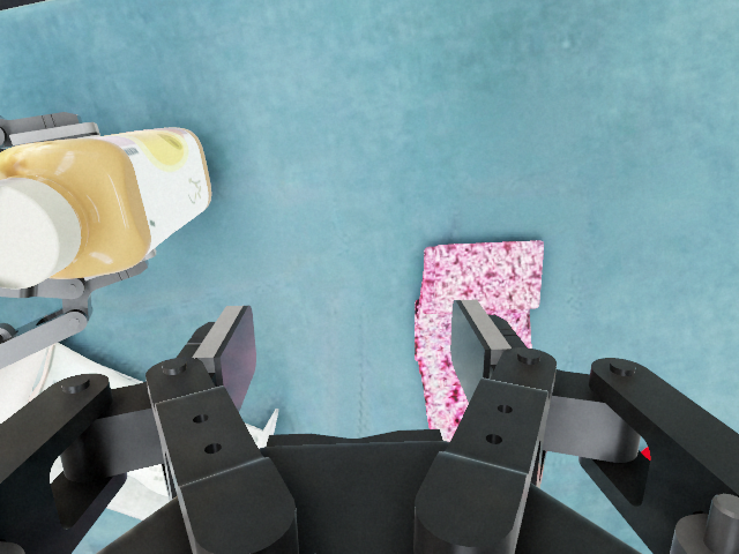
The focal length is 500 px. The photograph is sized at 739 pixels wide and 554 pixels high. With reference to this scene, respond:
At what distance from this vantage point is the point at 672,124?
0.38 meters

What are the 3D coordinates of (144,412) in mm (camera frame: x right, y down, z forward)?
(-47, 28, 104)

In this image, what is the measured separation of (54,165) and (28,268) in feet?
0.16

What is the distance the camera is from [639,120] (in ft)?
1.24

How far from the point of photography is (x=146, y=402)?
10.7 centimetres

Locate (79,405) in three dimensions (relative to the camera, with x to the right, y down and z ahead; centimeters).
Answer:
(-5.6, 2.5, 9.7)

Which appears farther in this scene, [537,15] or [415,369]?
[415,369]

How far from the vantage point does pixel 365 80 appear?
36.3 centimetres

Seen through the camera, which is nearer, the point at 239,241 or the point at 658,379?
the point at 658,379

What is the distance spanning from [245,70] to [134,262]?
184mm

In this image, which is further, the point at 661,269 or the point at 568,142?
the point at 661,269

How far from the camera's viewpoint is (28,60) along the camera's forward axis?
0.35 metres

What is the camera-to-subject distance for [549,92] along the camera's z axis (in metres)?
0.37

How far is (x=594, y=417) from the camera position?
106 millimetres

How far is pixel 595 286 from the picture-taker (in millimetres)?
420

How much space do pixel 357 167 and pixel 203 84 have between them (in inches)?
4.89

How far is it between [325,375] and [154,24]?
0.30m
